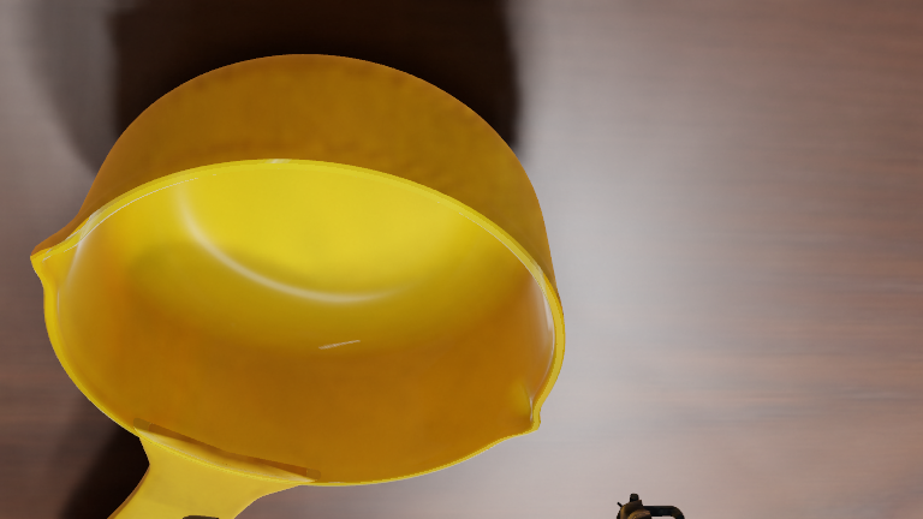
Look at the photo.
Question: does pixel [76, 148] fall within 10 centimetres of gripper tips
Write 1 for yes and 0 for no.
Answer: 1

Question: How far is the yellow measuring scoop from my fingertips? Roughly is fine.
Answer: 7 centimetres

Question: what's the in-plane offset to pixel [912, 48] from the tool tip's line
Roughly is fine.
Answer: 7 centimetres right / 3 centimetres up

